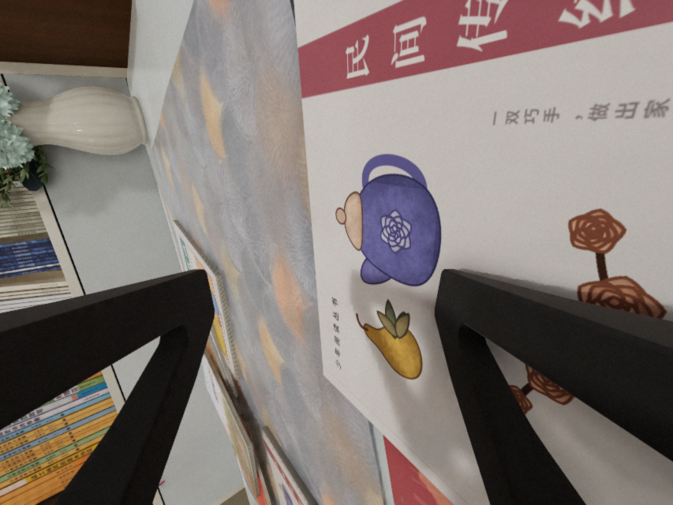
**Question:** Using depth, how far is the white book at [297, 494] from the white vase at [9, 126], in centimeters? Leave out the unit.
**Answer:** 61.6

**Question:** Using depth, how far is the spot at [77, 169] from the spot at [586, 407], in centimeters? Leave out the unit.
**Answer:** 75.1

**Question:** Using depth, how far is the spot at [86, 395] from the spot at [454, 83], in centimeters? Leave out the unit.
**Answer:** 86.9

